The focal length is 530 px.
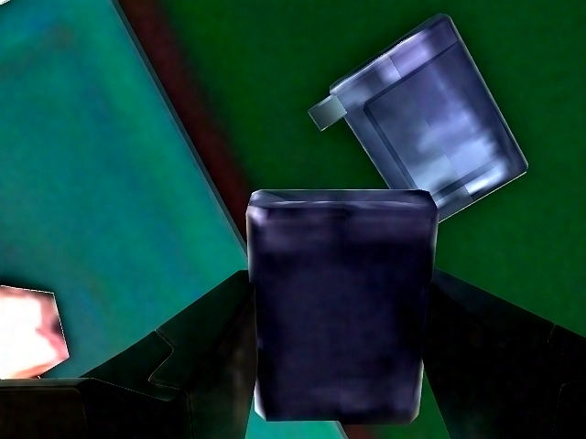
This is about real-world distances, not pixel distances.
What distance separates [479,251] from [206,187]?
0.282 ft

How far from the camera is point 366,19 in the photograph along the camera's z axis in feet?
0.461

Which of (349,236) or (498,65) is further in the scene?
(498,65)

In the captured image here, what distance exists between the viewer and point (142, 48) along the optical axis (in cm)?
14.4

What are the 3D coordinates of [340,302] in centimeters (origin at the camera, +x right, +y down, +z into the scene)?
(0.9, 1.5, 9.8)

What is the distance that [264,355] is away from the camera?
0.336 ft

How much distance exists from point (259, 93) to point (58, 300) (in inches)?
3.56

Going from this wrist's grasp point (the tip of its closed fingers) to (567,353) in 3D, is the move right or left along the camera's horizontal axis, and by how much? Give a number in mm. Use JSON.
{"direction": "right", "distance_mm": 27}

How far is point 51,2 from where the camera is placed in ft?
0.440

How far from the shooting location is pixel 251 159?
0.156 meters

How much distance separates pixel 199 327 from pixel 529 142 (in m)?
0.117

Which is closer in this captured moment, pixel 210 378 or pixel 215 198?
pixel 210 378

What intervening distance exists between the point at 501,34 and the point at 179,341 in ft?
0.389

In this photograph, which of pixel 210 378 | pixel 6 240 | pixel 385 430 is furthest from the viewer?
pixel 385 430

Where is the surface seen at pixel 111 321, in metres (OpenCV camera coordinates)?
(-0.058, 0.033, 0.171)

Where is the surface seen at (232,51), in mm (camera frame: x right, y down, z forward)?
(-16, -45, 144)

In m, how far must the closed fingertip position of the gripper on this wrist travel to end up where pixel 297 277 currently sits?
0.018

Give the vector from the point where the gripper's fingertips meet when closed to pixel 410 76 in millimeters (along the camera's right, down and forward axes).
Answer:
(22, -51, 21)

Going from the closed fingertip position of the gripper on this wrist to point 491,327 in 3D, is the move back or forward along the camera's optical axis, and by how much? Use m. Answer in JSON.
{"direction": "back", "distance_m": 0.036}

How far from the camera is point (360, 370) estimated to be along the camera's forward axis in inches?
4.04

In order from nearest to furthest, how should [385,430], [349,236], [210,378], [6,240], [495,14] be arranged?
[210,378] < [349,236] < [495,14] < [6,240] < [385,430]

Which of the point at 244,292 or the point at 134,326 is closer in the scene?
the point at 244,292

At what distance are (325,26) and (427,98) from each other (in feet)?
0.108

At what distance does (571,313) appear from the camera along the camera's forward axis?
6.87 inches

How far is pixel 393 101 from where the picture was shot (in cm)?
13.6

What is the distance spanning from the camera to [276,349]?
0.102 meters

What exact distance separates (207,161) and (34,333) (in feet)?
0.254
